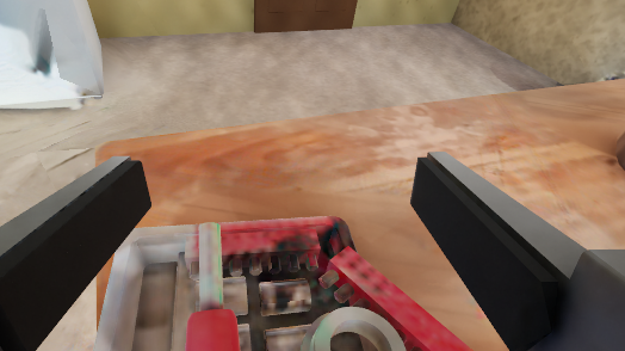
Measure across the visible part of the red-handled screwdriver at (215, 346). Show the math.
Actual size ~ 1.7 cm
Edges: (185, 347), (239, 346)
Size in the image = sqrt((239 - 185)**2 + (347 - 346)**2) = 54 px
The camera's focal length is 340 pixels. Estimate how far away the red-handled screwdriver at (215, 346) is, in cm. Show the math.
Depth = focal length * actual size / size in the image = 340 * 1.7 / 54 = 10.7 cm
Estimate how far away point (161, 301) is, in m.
0.164
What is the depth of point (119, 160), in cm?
7.7
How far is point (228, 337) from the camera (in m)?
0.105
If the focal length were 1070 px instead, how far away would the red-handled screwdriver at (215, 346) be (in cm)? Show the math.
Depth = focal length * actual size / size in the image = 1070 * 1.7 / 54 = 33.7 cm
